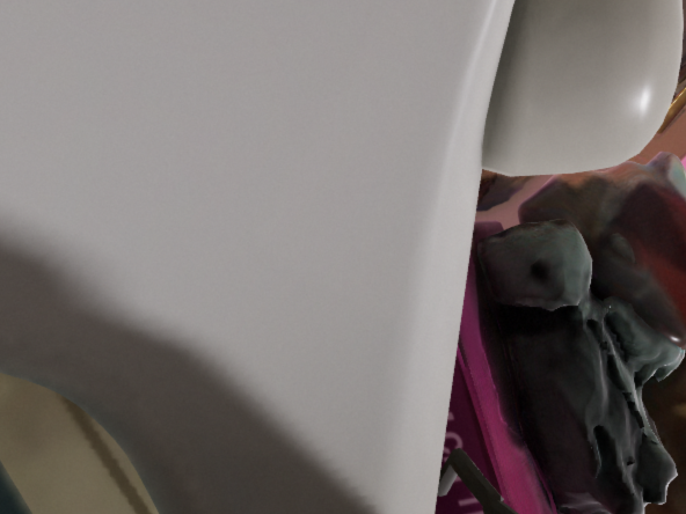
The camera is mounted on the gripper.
the spot at (648, 474) depth - 47.8 cm
distance from camera to the spot at (685, 281) - 51.6 cm
camera-to-spot at (444, 277) distance - 4.4 cm
estimated 3D distance, the spot at (401, 511) to the grey crumpled cloth located at (605, 354) - 45.7 cm
the grey crumpled cloth located at (605, 354) distance to camera - 49.2 cm
